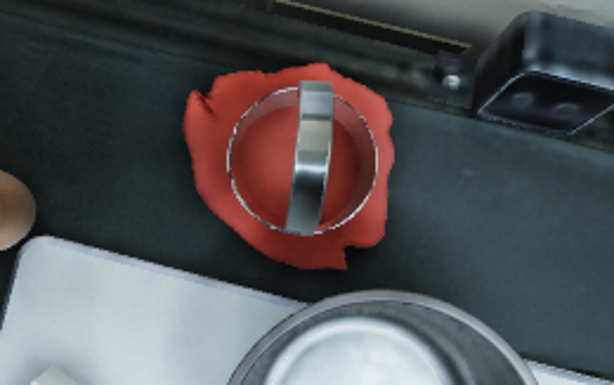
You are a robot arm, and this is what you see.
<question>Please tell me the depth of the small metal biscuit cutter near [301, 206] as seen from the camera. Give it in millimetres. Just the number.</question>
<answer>187</answer>
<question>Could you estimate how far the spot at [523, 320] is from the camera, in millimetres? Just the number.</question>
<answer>272</answer>
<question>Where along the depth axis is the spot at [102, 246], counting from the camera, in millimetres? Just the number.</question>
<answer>257</answer>
